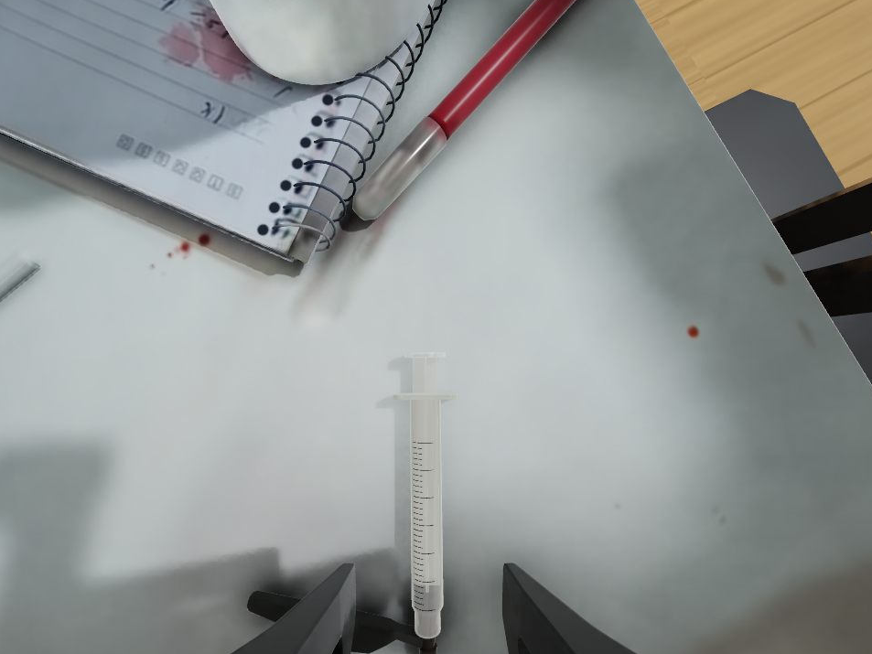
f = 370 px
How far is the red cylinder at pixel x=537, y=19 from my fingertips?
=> ~18.1cm
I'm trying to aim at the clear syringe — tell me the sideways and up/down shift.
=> Left: 0.1cm, up: 3.3cm
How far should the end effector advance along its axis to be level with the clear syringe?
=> ~3.5cm
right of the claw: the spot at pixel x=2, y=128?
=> Nope
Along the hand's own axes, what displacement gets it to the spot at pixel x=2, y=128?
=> Left: 14.3cm, up: 12.6cm, forward: 5.0cm
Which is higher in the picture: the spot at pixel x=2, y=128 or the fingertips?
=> The spot at pixel x=2, y=128
